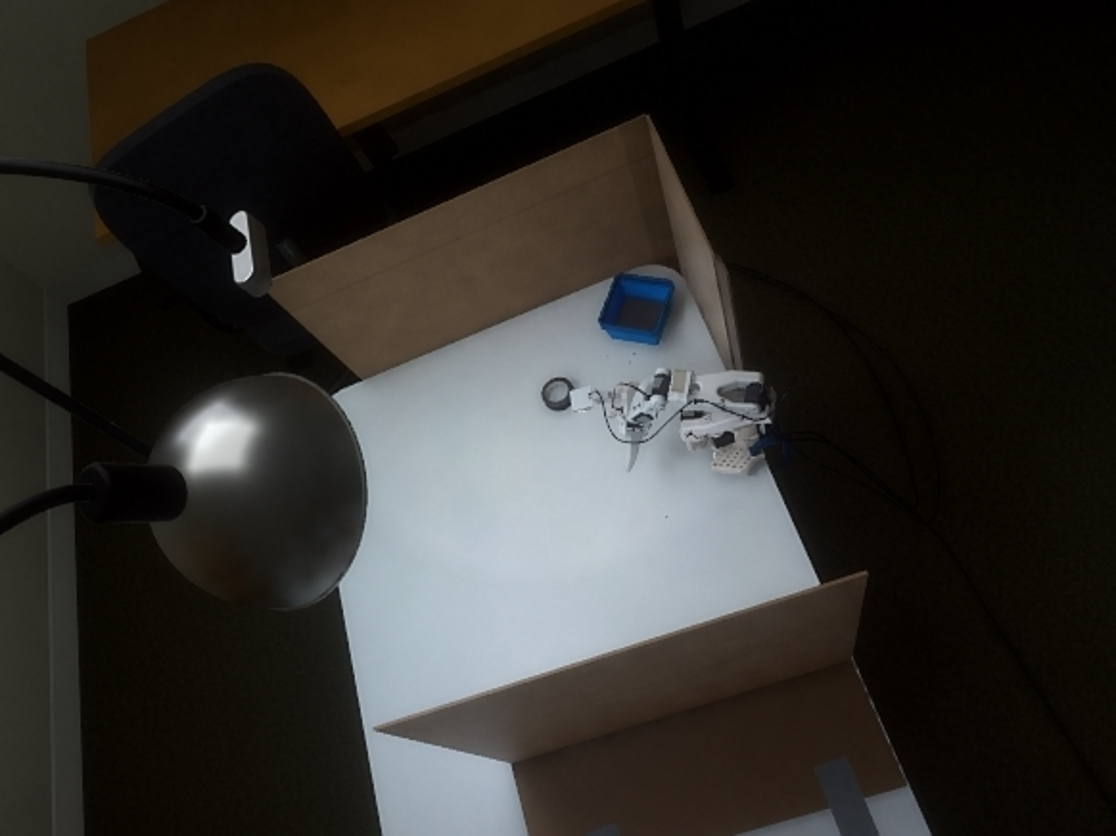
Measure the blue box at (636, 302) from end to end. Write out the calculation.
Physical span ≈ 11.9 cm
Opposite edges: (630, 340), (641, 276)
Span in the image = √((641 - 630)² + (340 - 276)²) = 65 px
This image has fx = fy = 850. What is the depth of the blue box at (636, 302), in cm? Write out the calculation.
Distance from the camera = focal length × physical span / span in the image = 850 × 11.9 / 65 = 155.6 cm
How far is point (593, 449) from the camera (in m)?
1.46
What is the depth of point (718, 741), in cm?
123.1
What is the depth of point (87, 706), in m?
2.40
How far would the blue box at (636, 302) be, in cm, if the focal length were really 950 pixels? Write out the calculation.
Distance from the camera = focal length × physical span / span in the image = 950 × 11.9 / 65 = 173.9 cm
